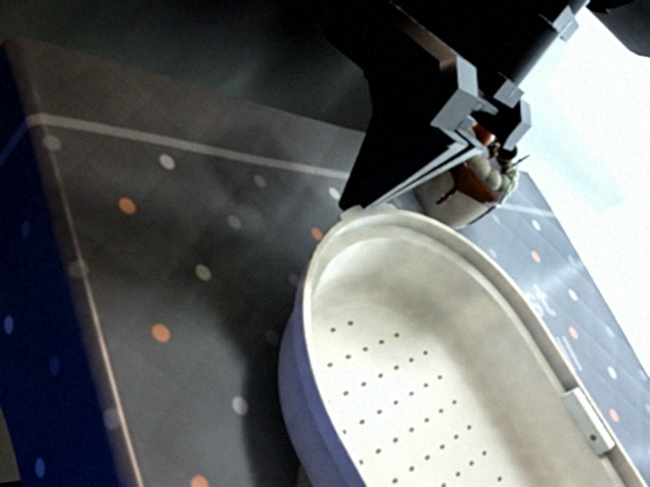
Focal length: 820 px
Question: Estimate the depth separation of the spot at (580, 372) relative to the spot at (544, 411).
[A] 52.7 cm
[B] 12.5 cm
[C] 6.1 cm
[D] 25.6 cm
Answer: [B] 12.5 cm

Question: Estimate the depth separation of the spot at (453, 251) relative to the spot at (89, 326).
[A] 20.5 cm
[B] 29.0 cm
[C] 14.5 cm
Answer: [C] 14.5 cm

Question: What depth would a depth sensor at the camera report for the spot at (313, 390)?
[A] 33.7 cm
[B] 53.2 cm
Answer: [A] 33.7 cm

Question: What's the z-distance of the spot at (208, 342) from the camera?
[A] 38.1 cm
[B] 133.0 cm
[C] 20.4 cm
[D] 71.2 cm
Answer: [A] 38.1 cm

